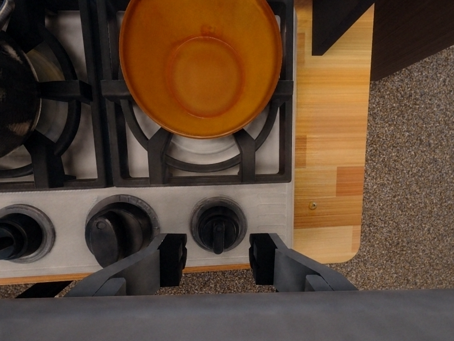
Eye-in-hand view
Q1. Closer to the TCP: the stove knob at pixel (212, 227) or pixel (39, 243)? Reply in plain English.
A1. the stove knob at pixel (212, 227)

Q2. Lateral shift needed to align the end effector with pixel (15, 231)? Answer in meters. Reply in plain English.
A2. 0.147 m to the left, more or less.

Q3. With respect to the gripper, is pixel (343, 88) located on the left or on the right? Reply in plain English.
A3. right

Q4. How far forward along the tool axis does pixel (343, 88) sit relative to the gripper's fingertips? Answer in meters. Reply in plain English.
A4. 0.055 m more.

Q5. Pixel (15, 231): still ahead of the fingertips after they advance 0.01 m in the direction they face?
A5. Yes.

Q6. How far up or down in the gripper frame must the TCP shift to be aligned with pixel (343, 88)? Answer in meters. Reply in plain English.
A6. Offset is 0.111 m up.

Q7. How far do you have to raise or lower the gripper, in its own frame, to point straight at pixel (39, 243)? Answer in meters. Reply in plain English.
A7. Shift 0.018 m down.

